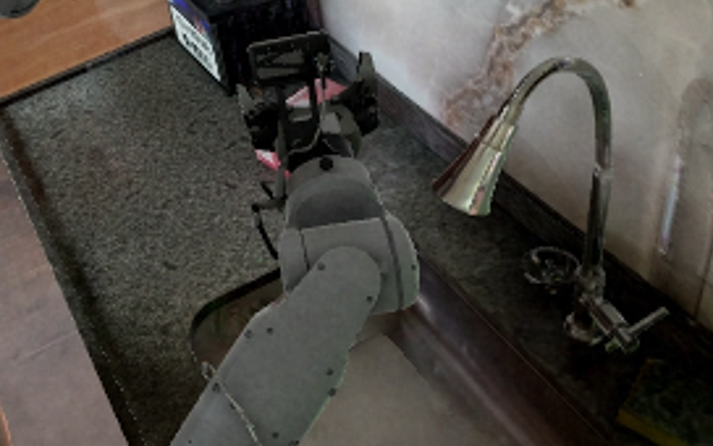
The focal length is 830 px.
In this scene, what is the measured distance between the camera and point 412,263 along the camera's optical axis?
0.658 metres

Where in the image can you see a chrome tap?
[483,153]

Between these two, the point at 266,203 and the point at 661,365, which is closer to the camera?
the point at 266,203

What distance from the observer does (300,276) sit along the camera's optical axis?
2.115 ft

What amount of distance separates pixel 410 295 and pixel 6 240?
2029 mm

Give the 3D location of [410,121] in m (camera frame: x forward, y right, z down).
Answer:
(1.188, 0.070, -0.141)

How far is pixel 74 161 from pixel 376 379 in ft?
1.804

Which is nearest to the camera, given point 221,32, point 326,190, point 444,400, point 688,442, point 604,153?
point 326,190

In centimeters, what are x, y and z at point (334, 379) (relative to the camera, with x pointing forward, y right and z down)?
(63.6, -1.9, 11.5)

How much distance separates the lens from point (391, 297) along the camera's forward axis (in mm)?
660

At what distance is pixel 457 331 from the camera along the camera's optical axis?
3.464 ft

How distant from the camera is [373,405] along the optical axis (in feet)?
3.448

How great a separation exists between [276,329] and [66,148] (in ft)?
2.468

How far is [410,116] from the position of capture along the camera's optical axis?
1181mm

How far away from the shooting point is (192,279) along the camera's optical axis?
1031mm

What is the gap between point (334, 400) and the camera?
1.058m

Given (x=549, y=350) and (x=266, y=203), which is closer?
(x=266, y=203)

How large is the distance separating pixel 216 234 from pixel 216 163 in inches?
5.68
